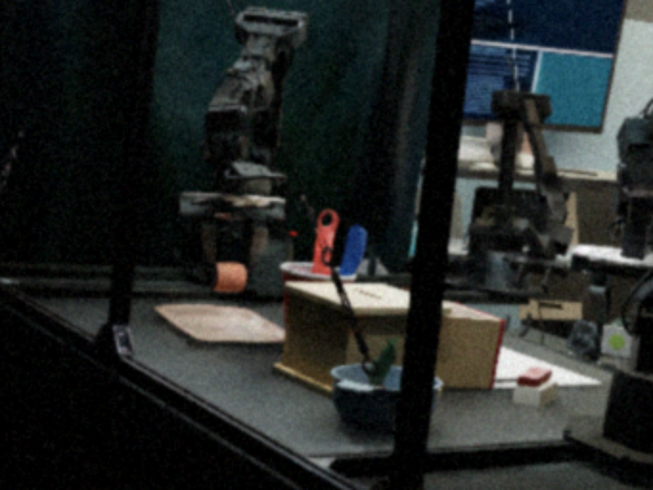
distance from camera to pixel (177,270) (feet): 7.5
distance from camera to the tray at (211,322) (feet): 6.3
distance from camera to pixel (232,355) (feet): 5.7
distance from camera to pixel (466,435) (feet): 4.8
distance from camera to pixel (223,37) (feet): 7.7
distance from camera to pixel (556,226) (feet): 7.4
